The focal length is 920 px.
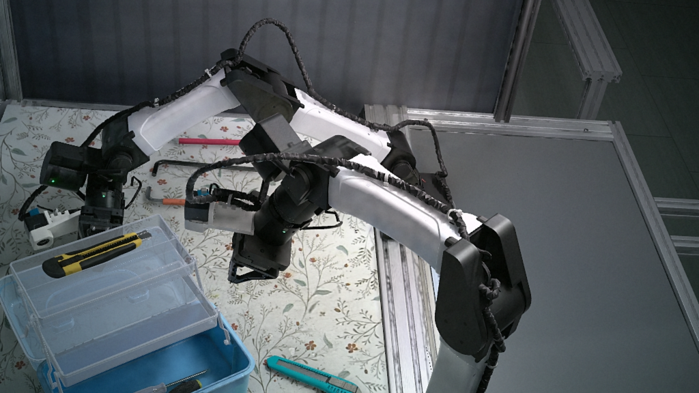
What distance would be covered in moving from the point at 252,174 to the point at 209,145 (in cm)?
11.7

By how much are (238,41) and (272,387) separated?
2.475 feet

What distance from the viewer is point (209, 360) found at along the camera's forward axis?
1.39 meters

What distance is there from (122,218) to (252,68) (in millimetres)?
316

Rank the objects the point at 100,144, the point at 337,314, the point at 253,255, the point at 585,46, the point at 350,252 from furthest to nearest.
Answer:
the point at 585,46 → the point at 100,144 → the point at 350,252 → the point at 337,314 → the point at 253,255

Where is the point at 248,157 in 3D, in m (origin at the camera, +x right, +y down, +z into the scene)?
(-0.111, -0.042, 1.014)

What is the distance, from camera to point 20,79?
74.01 inches

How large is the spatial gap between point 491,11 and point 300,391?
855 mm

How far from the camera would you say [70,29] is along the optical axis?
1803 millimetres

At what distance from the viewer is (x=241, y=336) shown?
143.6 centimetres

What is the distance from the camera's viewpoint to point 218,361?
138.9cm

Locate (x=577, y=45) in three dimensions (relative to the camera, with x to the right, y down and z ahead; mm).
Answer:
(549, -365, 2229)

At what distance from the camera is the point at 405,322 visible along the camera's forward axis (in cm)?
149.1

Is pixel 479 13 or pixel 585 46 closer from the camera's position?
pixel 479 13

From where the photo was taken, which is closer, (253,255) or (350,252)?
(253,255)

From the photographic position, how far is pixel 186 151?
176.5 cm

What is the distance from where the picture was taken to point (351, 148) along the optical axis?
1.08m

